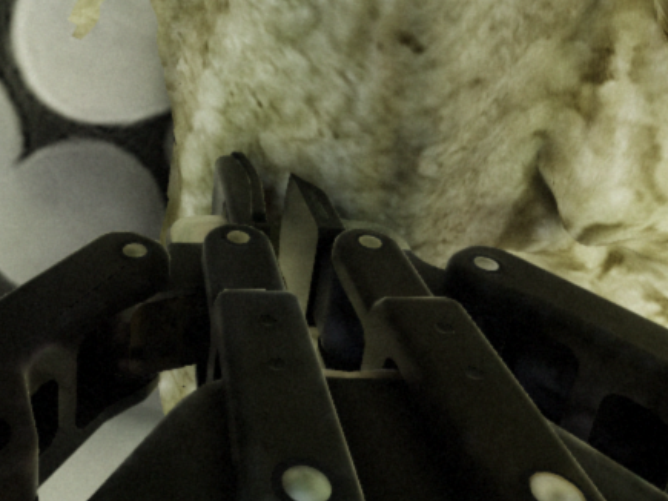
Question: Compare the depth of the spot at (206, 400) and the spot at (644, 335); which is closer to the camera?
Answer: The spot at (206, 400).

Question: Tell me: the spot at (469, 432) or the spot at (317, 228), which is nearer the camera?
Answer: The spot at (469, 432).

Question: Estimate the distance between the camera and the spot at (662, 498). I need it in centimeters.
Answer: 9.9 cm.

Question: is the spot at (177, 309) nearer to camera compared to the spot at (89, 39)
Answer: Yes.

Question: If you measured straight from the spot at (206, 400) to the spot at (662, 498) with a ruler, what would you get in centimeters?
Answer: 5.2 cm.

